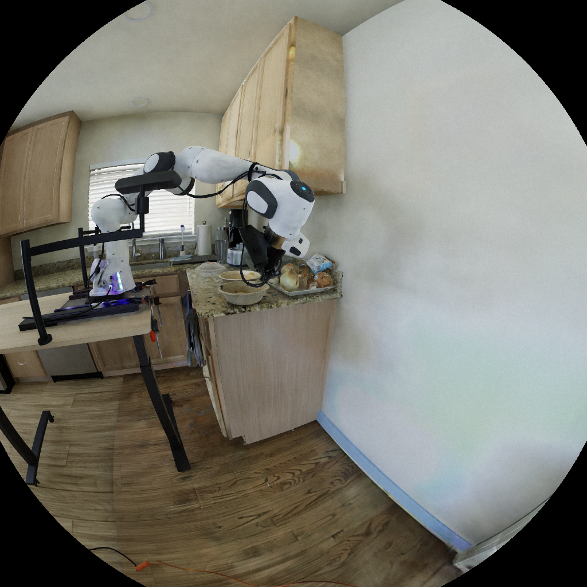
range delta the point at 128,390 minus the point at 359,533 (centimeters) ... 78.9
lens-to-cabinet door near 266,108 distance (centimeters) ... 86.1
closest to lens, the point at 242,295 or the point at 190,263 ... point at 242,295
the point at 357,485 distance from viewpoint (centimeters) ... 86.4
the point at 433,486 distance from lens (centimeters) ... 58.8
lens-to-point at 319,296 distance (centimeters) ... 101.6
